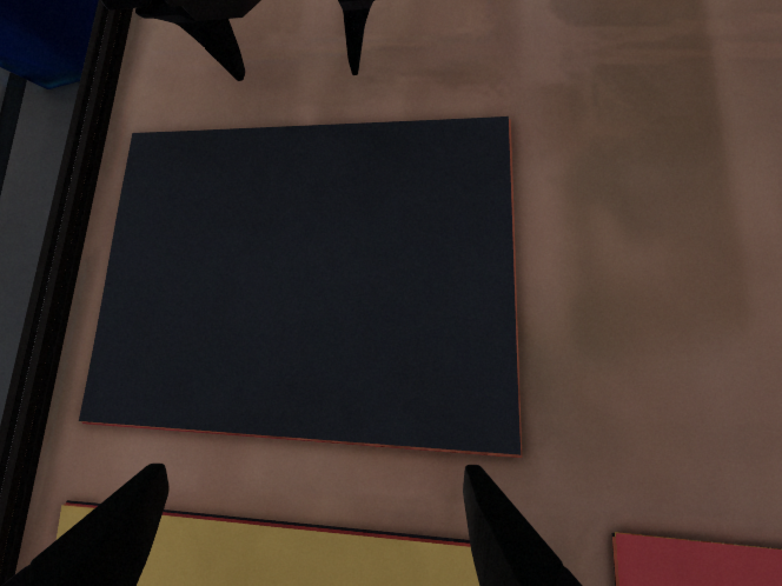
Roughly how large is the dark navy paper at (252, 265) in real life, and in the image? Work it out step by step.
Actual span ~ 30.4 cm
Edges: (109, 255), (514, 286)
Span in the image = sqrt((514 - 109)**2 + (286 - 255)**2) = 406 px
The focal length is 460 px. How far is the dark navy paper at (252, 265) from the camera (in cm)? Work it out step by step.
Distance = focal length * actual span / span in the image = 460 * 30.4 / 406 = 34.4 cm
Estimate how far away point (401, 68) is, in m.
0.36
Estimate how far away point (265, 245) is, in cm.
34.0
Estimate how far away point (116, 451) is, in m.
0.33
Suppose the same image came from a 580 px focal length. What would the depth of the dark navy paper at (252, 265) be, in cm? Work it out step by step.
Distance = focal length * actual span / span in the image = 580 * 30.4 / 406 = 43.4 cm
